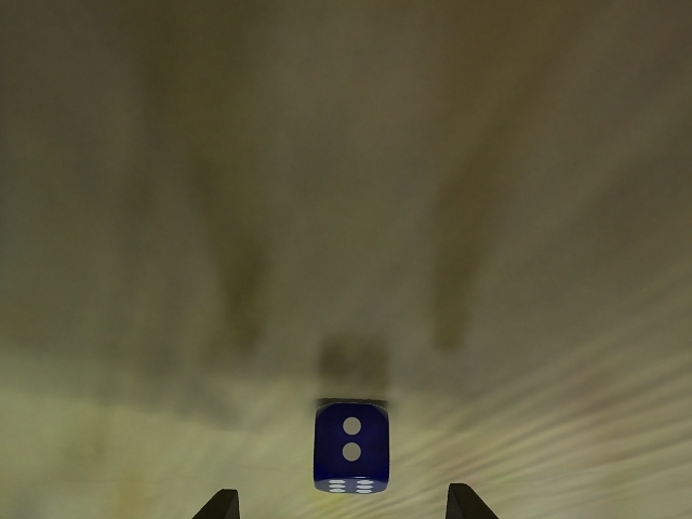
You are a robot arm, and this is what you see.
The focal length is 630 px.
depth excess of point (398, 443) over the blue die at (361, 438): 2.5 centimetres.
viewer distance to point (38, 427): 12.1 centimetres.
3D dist the blue die at (361, 438) to point (398, 443): 2.8 centimetres.
point (279, 45) z distance from camera: 4.4 centimetres.
viewer distance to point (430, 292): 7.3 centimetres.
front-most of point (165, 409), point (559, 351): Point (559, 351).
real distance point (559, 351) to point (279, 45): 6.1 centimetres.
